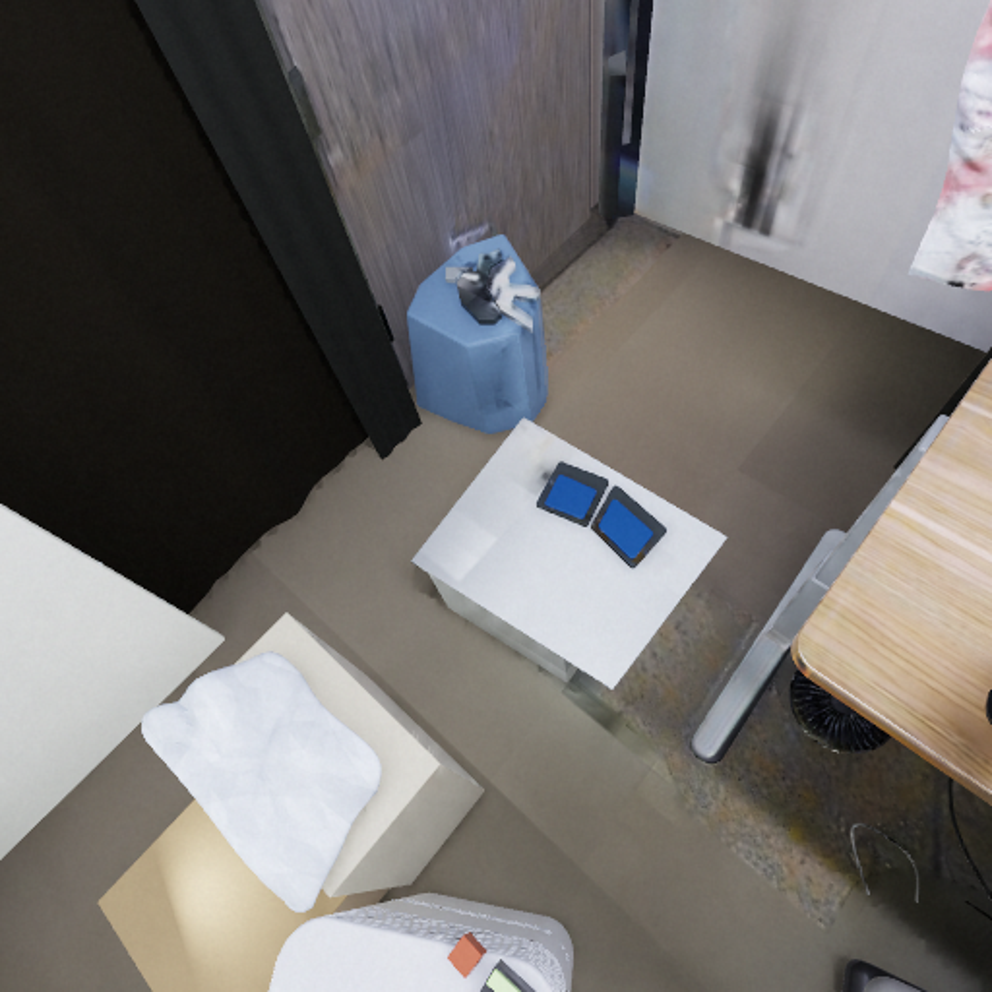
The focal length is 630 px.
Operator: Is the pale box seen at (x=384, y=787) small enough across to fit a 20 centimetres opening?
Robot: no
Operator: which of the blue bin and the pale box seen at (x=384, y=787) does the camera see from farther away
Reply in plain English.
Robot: My answer is the blue bin.
